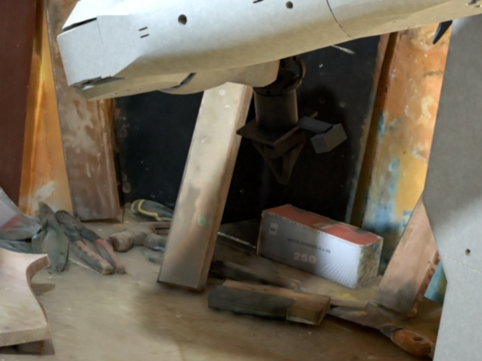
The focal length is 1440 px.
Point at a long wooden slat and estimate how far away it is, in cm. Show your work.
Position in the image: (183, 246)
Opposite edges: (182, 178), (228, 190)
Apparent size = √((228 − 182)² + (190 − 178)²) = 48 px
Physical size ≈ 7.0 cm
Distance = focal length × physical size / apparent size = 1440 × 7.0 / 48 = 210.0 cm
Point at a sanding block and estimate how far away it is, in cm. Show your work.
Position in the image: (270, 306)
Opposite edges: (211, 291), (326, 312)
Apparent size = √((326 − 211)² + (312 − 291)²) = 117 px
Physical size ≈ 16.4 cm
Distance = focal length × physical size / apparent size = 1440 × 16.4 / 117 = 201.8 cm
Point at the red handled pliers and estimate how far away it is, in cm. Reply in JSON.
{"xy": [99, 264], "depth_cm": 206.5}
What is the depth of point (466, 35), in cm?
150.9
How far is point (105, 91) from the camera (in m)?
1.501
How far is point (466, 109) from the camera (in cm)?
151.9
